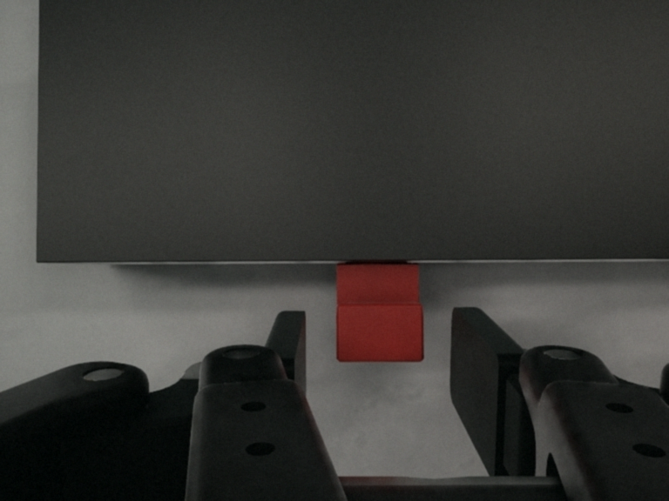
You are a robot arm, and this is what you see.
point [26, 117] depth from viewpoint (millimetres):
164
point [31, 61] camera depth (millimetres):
164
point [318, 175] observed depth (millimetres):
125
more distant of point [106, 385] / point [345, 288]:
point [345, 288]
